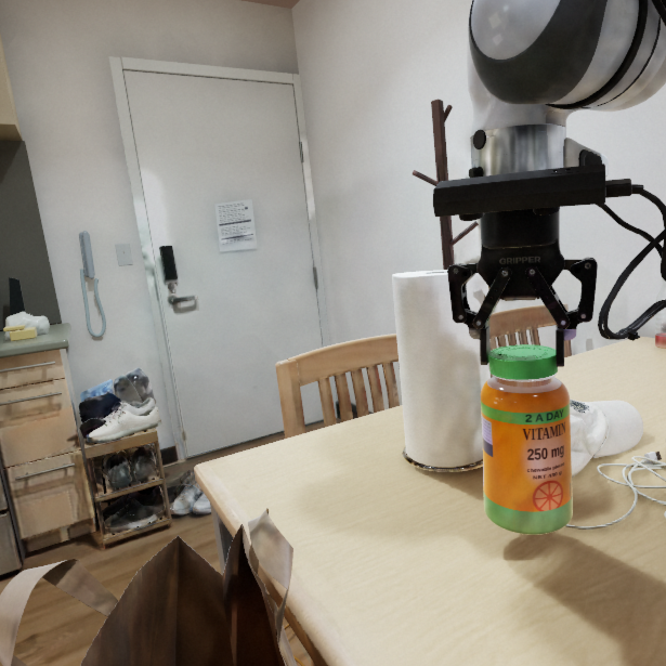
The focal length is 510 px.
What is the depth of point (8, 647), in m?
0.319
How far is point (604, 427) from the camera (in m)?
0.778
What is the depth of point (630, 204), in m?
1.517
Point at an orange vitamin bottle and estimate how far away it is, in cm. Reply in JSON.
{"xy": [526, 430], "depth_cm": 49.9}
